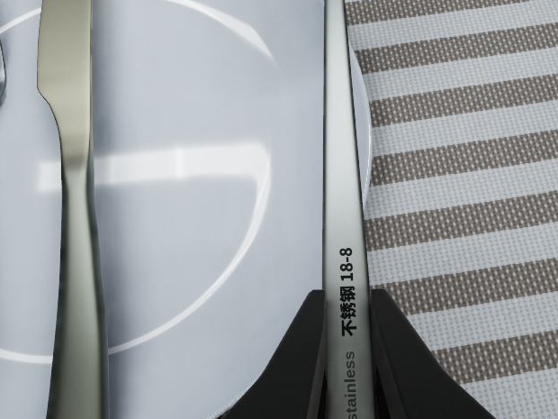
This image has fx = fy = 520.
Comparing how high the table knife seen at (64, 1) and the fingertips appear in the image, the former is higher.
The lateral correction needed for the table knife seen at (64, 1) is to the left.
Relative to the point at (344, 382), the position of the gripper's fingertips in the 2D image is higher.
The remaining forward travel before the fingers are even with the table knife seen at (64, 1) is 11.4 centimeters.
